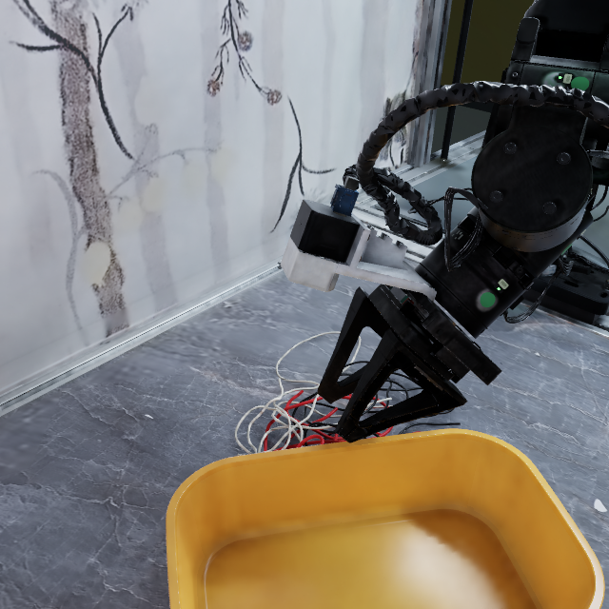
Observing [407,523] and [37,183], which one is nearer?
[407,523]

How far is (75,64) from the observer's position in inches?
24.74

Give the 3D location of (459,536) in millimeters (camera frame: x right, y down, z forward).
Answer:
(110, 165, 497)

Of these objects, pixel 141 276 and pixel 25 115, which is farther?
pixel 141 276

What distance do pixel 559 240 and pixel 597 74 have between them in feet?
0.371

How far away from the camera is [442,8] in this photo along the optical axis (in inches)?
39.00

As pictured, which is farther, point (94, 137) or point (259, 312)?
point (259, 312)

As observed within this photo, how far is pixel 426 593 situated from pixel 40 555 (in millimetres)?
262

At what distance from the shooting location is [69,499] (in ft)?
1.709

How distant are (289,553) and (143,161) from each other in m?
0.434

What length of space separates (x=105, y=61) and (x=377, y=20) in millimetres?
436

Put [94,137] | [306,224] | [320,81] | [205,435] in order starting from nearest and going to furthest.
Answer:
[306,224]
[205,435]
[94,137]
[320,81]

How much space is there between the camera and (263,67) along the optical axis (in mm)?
813

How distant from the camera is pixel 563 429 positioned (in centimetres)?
60.0

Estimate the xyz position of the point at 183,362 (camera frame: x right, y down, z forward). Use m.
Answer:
(-0.116, 0.055, 0.668)

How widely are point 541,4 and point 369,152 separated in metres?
0.179

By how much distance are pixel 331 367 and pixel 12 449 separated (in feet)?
0.905

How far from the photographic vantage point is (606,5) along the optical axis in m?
0.432

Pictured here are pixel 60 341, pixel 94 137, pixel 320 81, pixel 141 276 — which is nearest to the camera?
pixel 94 137

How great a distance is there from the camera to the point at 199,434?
1.915 ft

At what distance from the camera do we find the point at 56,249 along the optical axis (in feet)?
2.247

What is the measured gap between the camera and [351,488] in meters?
0.496

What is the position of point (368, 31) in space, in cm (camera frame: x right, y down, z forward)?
(8.6, -36.6, 93.8)
